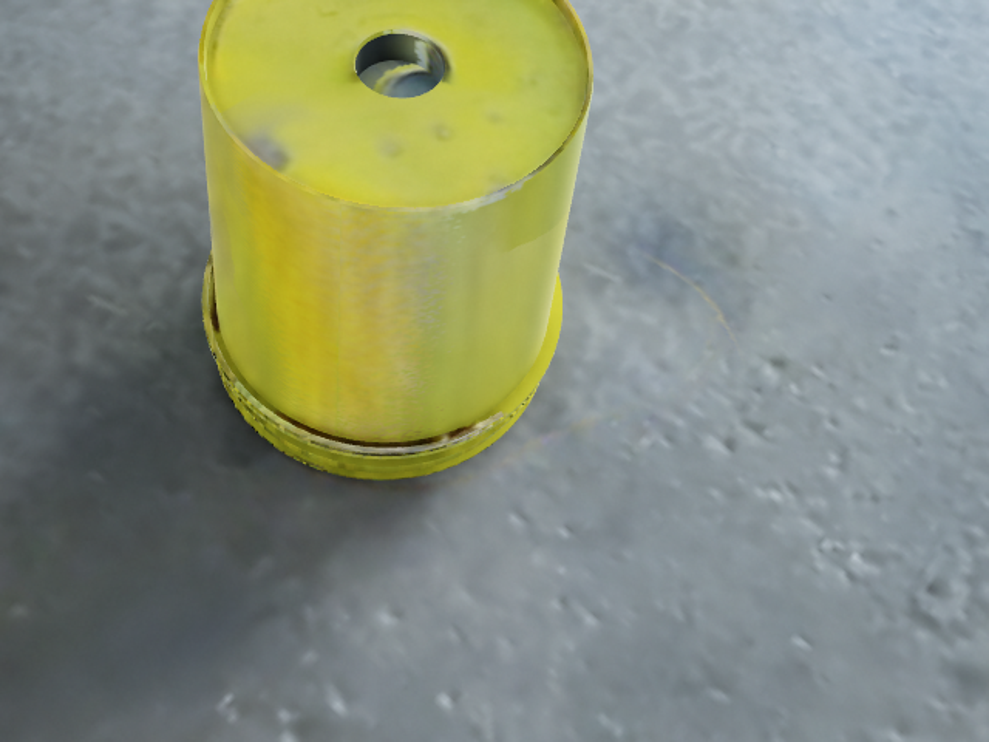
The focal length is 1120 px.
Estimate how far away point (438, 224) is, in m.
0.685
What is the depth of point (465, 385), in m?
0.874
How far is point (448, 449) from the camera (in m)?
0.929
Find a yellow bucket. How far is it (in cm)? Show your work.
Location: (391, 299)
Edges: (212, 240), (564, 240)
Span in the image = 564 − 212 = 352 px
Physical span ≈ 25.1 cm
Depth = focal length × physical span / span in the image = 1120 × 25.1 / 352 = 79.9 cm
